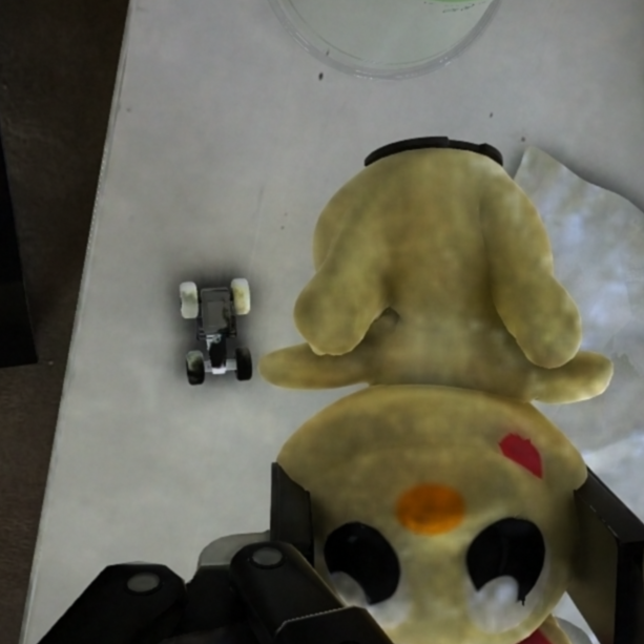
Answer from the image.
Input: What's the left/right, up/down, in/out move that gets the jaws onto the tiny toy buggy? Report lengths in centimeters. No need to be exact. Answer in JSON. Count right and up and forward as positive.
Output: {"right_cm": -5, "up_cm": 1, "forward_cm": 12}
